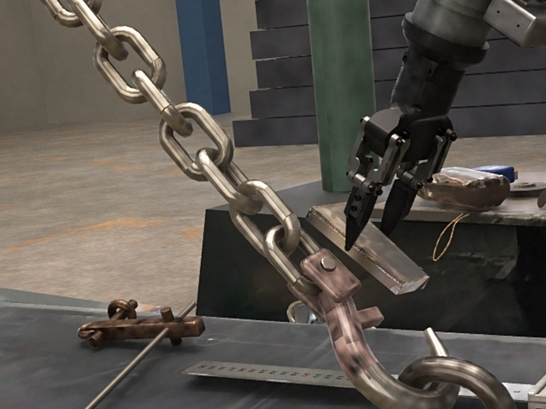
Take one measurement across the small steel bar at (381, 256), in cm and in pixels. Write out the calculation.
Real size ≈ 11.8 cm
Edges: (320, 205), (420, 289)
Size in the image = √((420 - 320)² + (289 - 205)²) = 131 px
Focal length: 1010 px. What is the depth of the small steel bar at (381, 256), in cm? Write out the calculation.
Distance = focal length · real size / size in the image = 1010 · 11.8 / 131 = 91.0 cm
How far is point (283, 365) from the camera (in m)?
0.663
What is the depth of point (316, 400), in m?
0.608
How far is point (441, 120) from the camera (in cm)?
83.7
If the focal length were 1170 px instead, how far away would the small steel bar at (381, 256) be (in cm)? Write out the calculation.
Distance = focal length · real size / size in the image = 1170 · 11.8 / 131 = 105.4 cm
